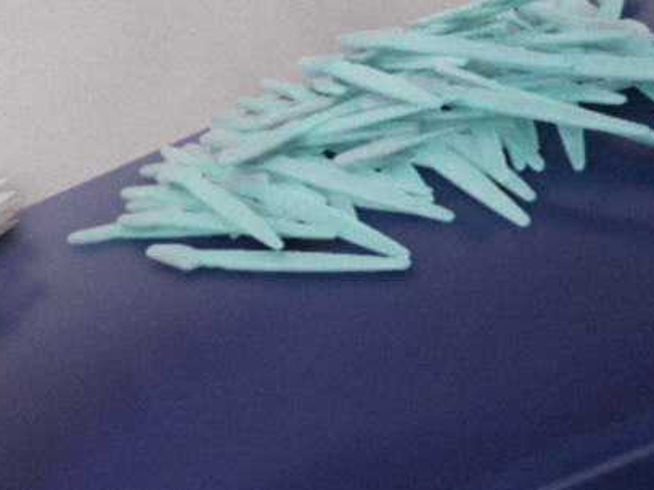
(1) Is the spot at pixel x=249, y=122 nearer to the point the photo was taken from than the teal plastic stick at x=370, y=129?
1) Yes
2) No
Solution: 2
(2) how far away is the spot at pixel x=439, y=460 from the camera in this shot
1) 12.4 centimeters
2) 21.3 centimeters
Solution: 2
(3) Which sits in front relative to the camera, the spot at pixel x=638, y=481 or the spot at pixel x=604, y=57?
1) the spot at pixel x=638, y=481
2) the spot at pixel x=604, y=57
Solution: 1
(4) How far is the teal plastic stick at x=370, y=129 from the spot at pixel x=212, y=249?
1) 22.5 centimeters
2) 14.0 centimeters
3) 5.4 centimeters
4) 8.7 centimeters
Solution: 4
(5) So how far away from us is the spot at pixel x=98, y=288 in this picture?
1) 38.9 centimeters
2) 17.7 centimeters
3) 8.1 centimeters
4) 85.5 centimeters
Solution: 1
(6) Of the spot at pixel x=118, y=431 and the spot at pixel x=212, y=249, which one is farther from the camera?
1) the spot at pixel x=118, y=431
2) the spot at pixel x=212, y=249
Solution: 2
